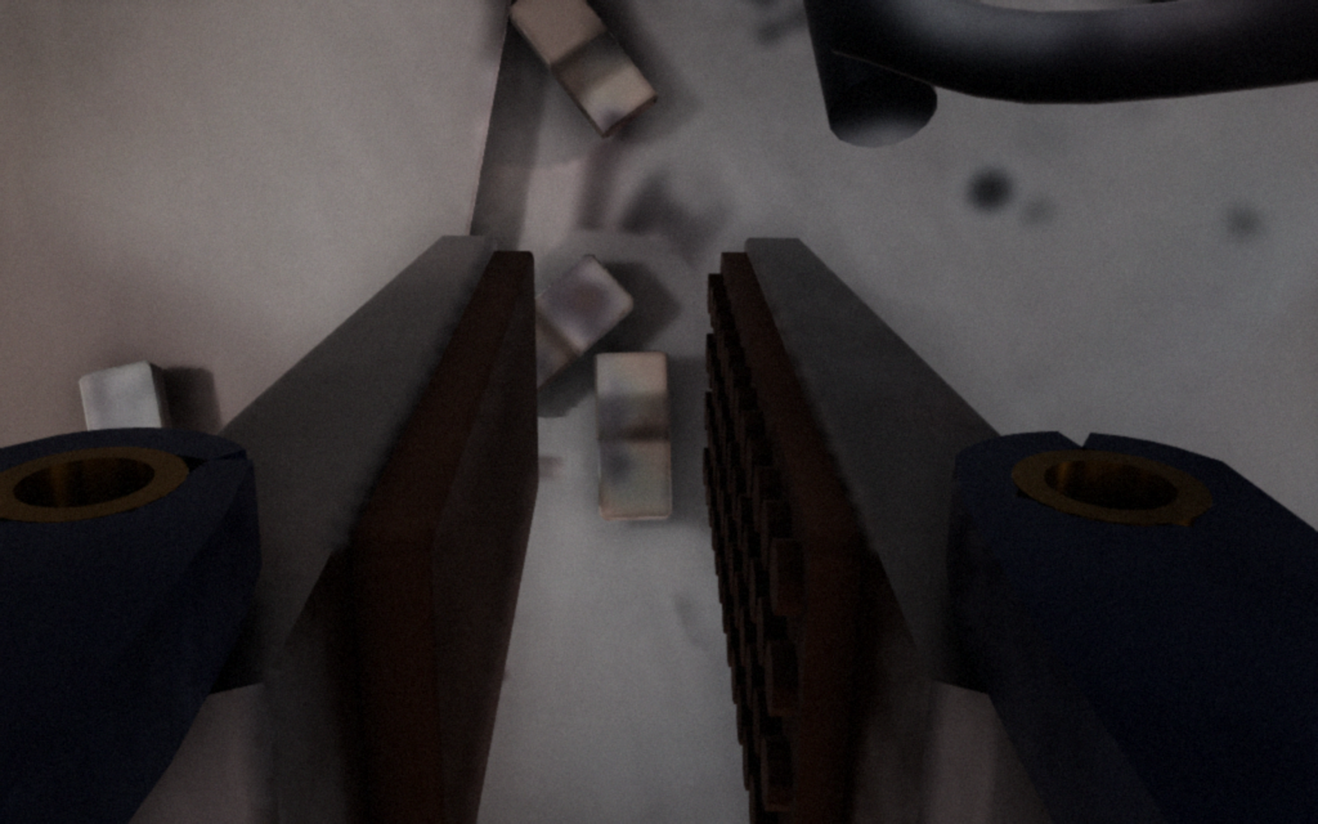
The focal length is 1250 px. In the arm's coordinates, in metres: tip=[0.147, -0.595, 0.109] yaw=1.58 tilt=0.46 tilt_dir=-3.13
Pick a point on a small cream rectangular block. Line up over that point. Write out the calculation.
Small cream rectangular block: at (628, 437)
Where the gripper would land: (621, 402)
Error right in the picture ≈ 0.000 m
Error up in the picture ≈ -0.003 m
Picture right, in the arm's axes = (cos(yaw), sin(yaw)) = (cos(1.58), sin(1.58)) = (-0.009, 1.000)
Picture up, in the arm's axes = (-sin(yaw), cos(yaw)) = (-1.000, -0.009)
Move = error right × picture right + error up × picture up = 0.000 × (-0.009, 1.000) + (-0.003) × (-1.000, -0.009) = (0.003, 0.000) m
Target = tip + move = (0.147, -0.595) + (0.003, 0.000) = (0.150, -0.595) m
Distance to move = √(0.003² + 0.000²) = 0.003 m
Lined up before moving (within 0.02 m)? 0.003 < 0.02, so yes
